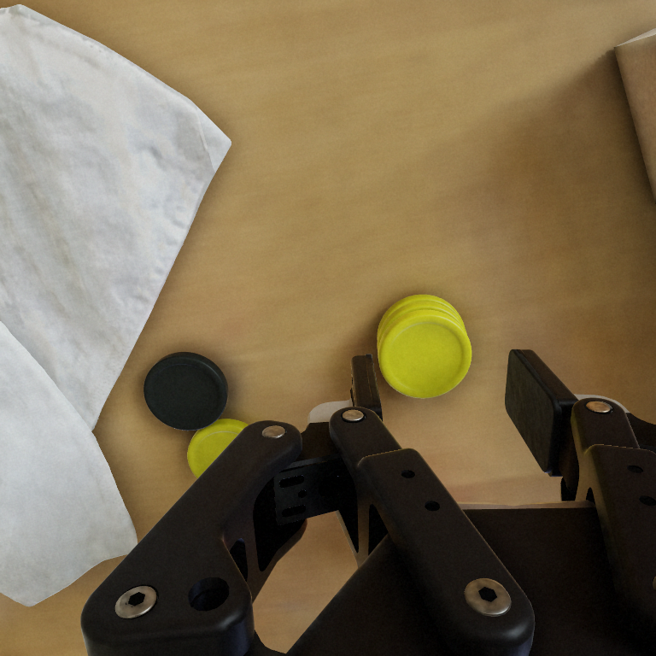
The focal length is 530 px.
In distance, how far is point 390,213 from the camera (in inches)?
7.12

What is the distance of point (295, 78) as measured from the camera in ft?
0.547

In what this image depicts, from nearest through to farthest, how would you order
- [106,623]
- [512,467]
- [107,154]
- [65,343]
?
[106,623] < [107,154] < [65,343] < [512,467]

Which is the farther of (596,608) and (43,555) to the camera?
(43,555)

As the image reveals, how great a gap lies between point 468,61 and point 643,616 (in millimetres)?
154

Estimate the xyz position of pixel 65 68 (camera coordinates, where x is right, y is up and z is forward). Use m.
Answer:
(-0.073, 0.072, 0.146)

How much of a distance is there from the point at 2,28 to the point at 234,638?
160 millimetres

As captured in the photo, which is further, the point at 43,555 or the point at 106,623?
the point at 43,555

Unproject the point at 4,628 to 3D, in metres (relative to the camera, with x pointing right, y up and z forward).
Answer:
(-0.154, -0.143, 0.252)

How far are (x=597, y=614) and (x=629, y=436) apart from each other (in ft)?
0.154

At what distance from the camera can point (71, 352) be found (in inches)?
7.45

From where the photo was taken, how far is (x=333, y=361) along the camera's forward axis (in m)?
0.201

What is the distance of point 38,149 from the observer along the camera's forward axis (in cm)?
15.8

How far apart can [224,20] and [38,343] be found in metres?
0.127

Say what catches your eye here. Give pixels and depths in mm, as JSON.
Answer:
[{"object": "black disc", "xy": [193, 387], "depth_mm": 199}, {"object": "yellow disc", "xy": [387, 322], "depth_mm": 183}]

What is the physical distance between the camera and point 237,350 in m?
0.200

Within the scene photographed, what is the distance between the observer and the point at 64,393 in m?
0.197

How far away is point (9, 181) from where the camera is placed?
0.165 meters
